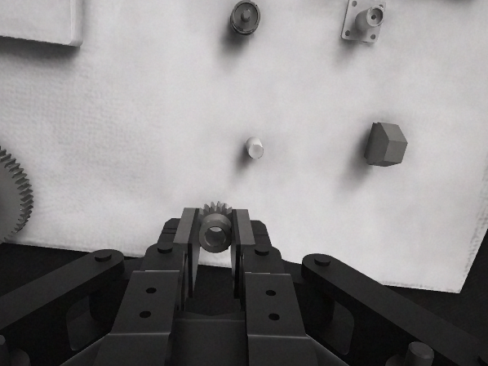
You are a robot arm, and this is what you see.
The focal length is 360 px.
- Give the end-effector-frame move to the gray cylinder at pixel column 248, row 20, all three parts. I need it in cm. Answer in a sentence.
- In the end effector's own frame, reaching the gray cylinder at pixel column 248, row 20 takes a move of 1.5 centimetres right, 8.6 centimetres up and 3.8 centimetres forward.
